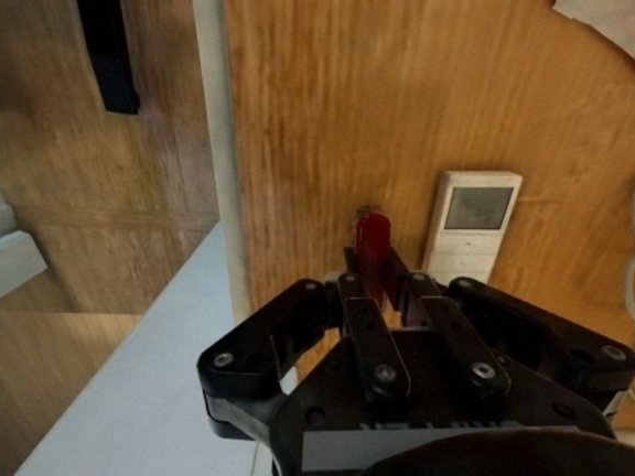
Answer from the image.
pixel (83, 365) distance to camera: 131.6cm
pixel (224, 363) distance to camera: 7.9cm
pixel (560, 241) distance to camera: 18.6cm
pixel (164, 410) distance to camera: 19.6cm
pixel (64, 144) distance to camera: 86.6cm
pixel (259, 38) distance to camera: 13.5cm
viewer distance to pixel (316, 111): 15.0cm
Distance (pixel (316, 111), pixel (64, 144)): 107.7cm
